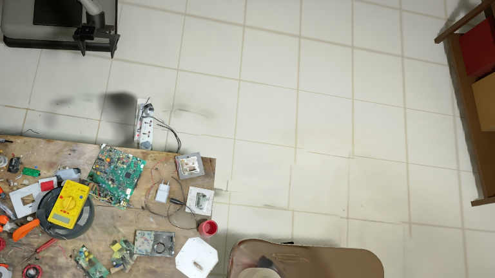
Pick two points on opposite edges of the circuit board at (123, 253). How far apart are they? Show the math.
Actual span: about 11.1 cm
Edge pixels: (123, 236), (124, 271)
Span in the image = sqrt((124 - 123)^2 + (271 - 236)^2) = 35 px
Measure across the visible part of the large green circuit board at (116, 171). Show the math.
Actual span: about 18.1 cm
Edge pixels: (104, 202), (124, 152)
Span in the image = sqrt((124 - 104)^2 + (202 - 152)^2) = 54 px
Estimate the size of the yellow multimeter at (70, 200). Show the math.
Actual span: about 13.1 cm
Edge pixels: (59, 225), (79, 183)
Span in the image = sqrt((79 - 59)^2 + (225 - 183)^2) = 47 px
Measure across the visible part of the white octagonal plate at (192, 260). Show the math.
Actual span: about 12.4 cm
Edge pixels: (185, 274), (208, 243)
Span in the image = sqrt((208 - 185)^2 + (274 - 243)^2) = 39 px
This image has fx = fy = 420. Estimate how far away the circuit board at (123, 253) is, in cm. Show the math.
Depth = focal length * actual span / span in the image = 420 * 11.1 / 35 = 133.2 cm
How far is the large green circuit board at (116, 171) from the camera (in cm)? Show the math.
Depth = focal length * actual span / span in the image = 420 * 18.1 / 54 = 140.8 cm
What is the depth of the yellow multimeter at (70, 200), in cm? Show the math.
Depth = focal length * actual span / span in the image = 420 * 13.1 / 47 = 117.1 cm
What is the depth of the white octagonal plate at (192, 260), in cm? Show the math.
Depth = focal length * actual span / span in the image = 420 * 12.4 / 39 = 133.5 cm
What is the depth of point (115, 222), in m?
1.406
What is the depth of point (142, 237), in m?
1.388
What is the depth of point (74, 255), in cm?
135.1
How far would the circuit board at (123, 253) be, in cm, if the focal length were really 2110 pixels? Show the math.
Depth = focal length * actual span / span in the image = 2110 * 11.1 / 35 = 669.2 cm
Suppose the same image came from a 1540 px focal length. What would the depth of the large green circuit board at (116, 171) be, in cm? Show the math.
Depth = focal length * actual span / span in the image = 1540 * 18.1 / 54 = 516.2 cm
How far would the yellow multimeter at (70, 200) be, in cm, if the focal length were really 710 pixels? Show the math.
Depth = focal length * actual span / span in the image = 710 * 13.1 / 47 = 197.9 cm
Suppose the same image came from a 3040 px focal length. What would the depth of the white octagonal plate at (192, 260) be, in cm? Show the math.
Depth = focal length * actual span / span in the image = 3040 * 12.4 / 39 = 966.6 cm
